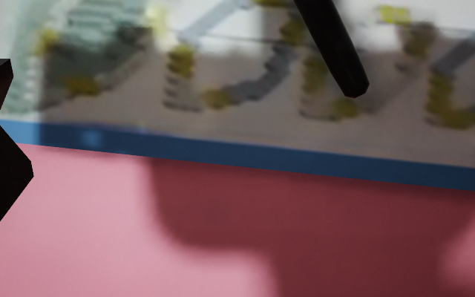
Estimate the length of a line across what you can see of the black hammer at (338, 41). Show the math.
Actual size ~ 1.0 cm
Opposite edges: (320, 51), (349, 36)
Apparent size = sqrt((349 - 320)**2 + (51 - 36)**2) = 33 px
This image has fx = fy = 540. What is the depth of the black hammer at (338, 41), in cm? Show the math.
Depth = focal length * actual size / apparent size = 540 * 1.0 / 33 = 16.4 cm
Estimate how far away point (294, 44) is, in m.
0.181
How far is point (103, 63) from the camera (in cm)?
18.2
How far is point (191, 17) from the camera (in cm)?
18.3
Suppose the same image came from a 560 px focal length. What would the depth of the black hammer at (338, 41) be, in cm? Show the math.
Depth = focal length * actual size / apparent size = 560 * 1.0 / 33 = 17.0 cm
